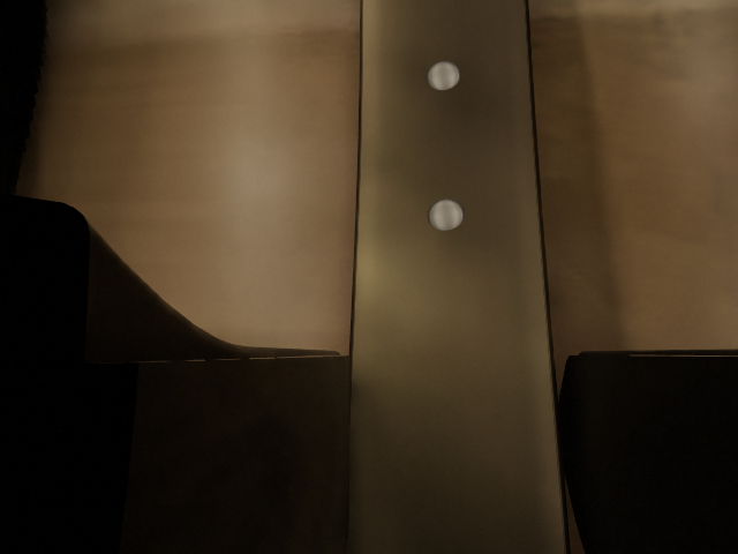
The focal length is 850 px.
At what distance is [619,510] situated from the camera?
0.246ft

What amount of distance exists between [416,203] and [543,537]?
40mm

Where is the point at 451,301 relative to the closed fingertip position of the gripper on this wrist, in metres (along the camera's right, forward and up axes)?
(0.000, 0.000, 0.010)

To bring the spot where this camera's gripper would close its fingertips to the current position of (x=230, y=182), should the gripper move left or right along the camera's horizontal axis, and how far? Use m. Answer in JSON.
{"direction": "left", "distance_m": 0.032}

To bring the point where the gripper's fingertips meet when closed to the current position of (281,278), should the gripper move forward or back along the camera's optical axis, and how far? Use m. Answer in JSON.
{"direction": "forward", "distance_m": 0.042}

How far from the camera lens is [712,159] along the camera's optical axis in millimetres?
128

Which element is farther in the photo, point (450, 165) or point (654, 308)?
point (654, 308)

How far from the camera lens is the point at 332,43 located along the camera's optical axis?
5.72 inches

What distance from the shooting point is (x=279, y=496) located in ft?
0.12

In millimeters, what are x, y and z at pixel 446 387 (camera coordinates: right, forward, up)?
(8, 93, -12)

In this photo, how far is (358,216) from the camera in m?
0.10

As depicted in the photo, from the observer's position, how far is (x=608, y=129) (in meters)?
0.13

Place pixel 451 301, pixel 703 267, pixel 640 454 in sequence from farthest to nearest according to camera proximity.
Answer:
pixel 703 267 → pixel 451 301 → pixel 640 454

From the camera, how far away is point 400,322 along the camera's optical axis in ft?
0.32

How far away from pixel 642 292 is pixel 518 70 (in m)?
0.04

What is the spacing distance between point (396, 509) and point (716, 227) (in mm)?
69

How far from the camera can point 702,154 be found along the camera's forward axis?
12.9cm

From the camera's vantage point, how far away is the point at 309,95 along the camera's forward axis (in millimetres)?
144

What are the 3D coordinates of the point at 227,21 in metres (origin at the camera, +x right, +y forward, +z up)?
(-0.025, 0.150, 0.045)

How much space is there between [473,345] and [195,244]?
65mm

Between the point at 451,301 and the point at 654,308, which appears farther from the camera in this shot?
the point at 654,308

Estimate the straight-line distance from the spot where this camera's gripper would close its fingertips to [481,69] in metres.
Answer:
0.04

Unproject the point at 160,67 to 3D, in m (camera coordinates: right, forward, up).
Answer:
(-0.037, 0.151, 0.037)

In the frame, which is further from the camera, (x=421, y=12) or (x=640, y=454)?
(x=421, y=12)

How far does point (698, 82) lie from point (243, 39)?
0.07m

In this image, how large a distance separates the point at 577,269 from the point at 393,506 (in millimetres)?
55

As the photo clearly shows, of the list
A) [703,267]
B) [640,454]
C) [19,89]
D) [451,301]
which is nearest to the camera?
[640,454]
